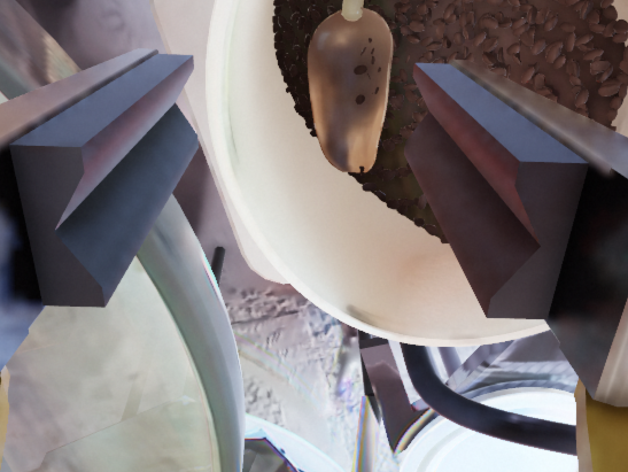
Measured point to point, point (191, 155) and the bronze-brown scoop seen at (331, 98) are 31.2 centimetres apart.
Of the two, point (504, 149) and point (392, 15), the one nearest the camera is point (504, 149).
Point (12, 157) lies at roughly 6.0 centimetres from the camera.
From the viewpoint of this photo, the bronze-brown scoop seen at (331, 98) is 41.8 centimetres away.
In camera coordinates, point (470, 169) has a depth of 9.3 centimetres.
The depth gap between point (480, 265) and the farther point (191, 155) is 4.6 centimetres.
